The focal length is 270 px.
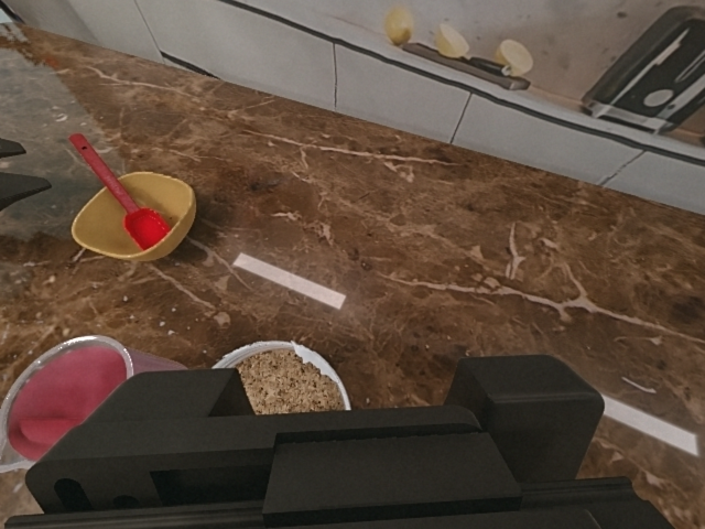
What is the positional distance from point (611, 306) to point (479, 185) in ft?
0.58

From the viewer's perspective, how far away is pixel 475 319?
246 mm

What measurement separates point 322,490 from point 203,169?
375mm

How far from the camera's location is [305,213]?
29.9cm

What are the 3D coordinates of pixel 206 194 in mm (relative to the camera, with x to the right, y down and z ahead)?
(-168, -80, 310)

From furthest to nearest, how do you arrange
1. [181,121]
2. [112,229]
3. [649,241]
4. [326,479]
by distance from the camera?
[181,121] → [649,241] → [112,229] → [326,479]

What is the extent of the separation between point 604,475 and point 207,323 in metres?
0.33

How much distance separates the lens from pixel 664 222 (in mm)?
303

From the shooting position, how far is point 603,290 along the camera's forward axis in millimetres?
262

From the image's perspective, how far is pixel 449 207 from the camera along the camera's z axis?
1.007 ft

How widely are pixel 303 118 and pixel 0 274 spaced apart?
0.36 meters

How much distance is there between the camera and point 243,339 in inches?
9.19

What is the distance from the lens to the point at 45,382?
0.15m

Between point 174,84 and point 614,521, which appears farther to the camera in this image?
point 174,84

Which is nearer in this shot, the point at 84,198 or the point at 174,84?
the point at 84,198

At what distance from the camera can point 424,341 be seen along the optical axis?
23.6cm

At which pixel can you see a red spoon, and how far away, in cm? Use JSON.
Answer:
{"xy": [137, 225], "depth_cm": 26.4}

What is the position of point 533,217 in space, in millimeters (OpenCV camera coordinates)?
(203, -53, 302)
